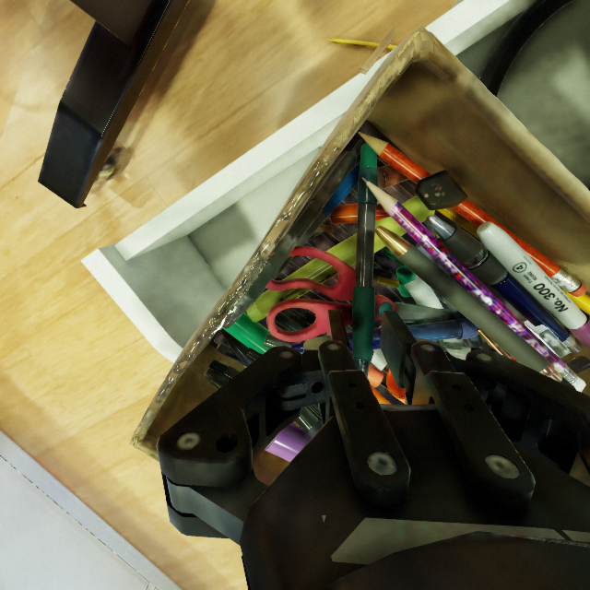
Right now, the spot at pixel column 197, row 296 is 17 cm from the gripper tips.
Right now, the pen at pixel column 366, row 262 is 4 cm from the gripper tips.
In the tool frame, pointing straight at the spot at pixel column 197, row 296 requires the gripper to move down.
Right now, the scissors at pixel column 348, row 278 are 3 cm from the gripper tips.
